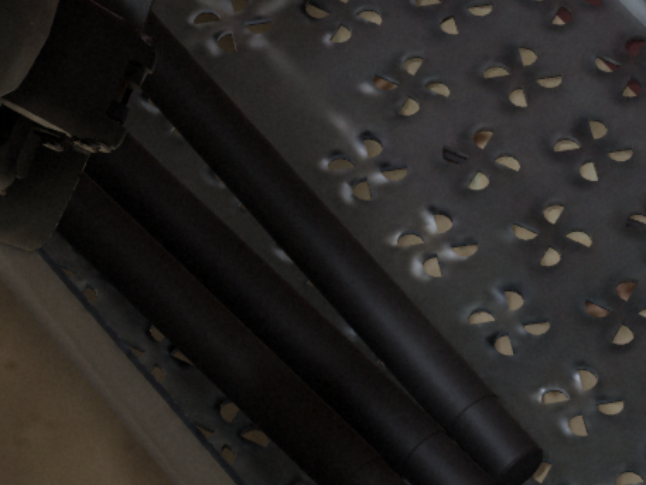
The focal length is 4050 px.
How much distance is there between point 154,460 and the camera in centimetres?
86.7

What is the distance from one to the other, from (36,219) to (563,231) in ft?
0.500

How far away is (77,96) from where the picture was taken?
75.1 centimetres

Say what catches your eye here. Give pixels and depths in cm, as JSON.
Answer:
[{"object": "black rod", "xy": [221, 139], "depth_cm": 89.7}]

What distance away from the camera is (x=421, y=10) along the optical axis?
93.5 cm

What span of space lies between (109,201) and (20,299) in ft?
0.095

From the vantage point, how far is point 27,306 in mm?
887

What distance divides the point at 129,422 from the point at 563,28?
0.479 ft

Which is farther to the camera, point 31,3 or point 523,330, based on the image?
point 523,330

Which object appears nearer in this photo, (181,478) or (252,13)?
(181,478)

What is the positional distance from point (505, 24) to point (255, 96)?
61 mm

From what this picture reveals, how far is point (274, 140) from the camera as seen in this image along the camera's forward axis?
913 millimetres

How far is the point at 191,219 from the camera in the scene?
0.883 m

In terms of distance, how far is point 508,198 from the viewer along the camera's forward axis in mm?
905

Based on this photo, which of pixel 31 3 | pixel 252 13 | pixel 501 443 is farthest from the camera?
pixel 252 13

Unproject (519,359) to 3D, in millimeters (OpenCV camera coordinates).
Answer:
(43, 26, 880)

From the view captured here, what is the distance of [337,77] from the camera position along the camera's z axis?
0.923 metres

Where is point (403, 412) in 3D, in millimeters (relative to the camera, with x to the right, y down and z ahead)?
(17, 36, 856)
